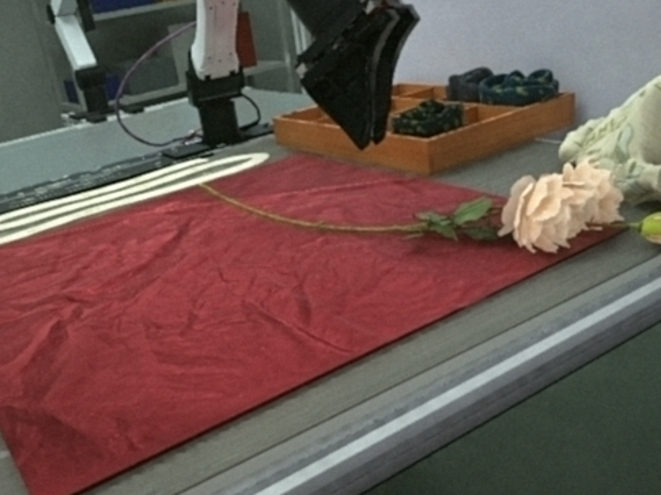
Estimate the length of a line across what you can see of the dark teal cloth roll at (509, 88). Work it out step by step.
Real span: about 10.0 cm
Endpoints: (478, 88), (558, 88)
Span in the image = 558 - 478 = 80 px
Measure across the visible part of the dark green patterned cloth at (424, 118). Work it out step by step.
Real span: about 8.7 cm
Endpoints: (390, 118), (463, 118)
Span in the image = 463 - 390 = 73 px
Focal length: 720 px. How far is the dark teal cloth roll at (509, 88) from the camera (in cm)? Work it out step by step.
Depth = focal length * real span / span in the image = 720 * 10.0 / 80 = 90.0 cm
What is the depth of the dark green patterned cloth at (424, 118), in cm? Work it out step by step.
Depth = focal length * real span / span in the image = 720 * 8.7 / 73 = 85.8 cm
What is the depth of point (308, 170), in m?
0.95
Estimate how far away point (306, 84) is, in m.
0.63
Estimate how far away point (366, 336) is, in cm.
50.7
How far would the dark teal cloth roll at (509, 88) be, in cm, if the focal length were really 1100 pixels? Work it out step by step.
Depth = focal length * real span / span in the image = 1100 * 10.0 / 80 = 137.5 cm
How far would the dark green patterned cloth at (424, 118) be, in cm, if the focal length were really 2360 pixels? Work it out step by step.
Depth = focal length * real span / span in the image = 2360 * 8.7 / 73 = 281.3 cm
